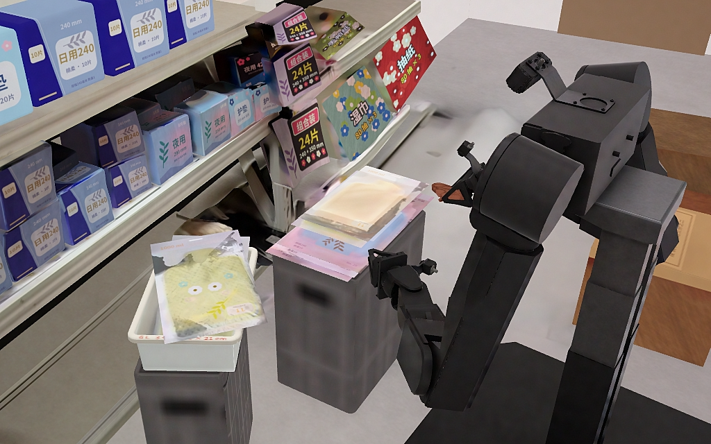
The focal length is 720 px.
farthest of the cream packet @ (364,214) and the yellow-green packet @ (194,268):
cream packet
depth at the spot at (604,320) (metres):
1.16
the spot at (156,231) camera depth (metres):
2.22
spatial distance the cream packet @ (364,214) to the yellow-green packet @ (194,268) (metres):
0.44
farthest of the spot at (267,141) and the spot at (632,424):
spot at (267,141)
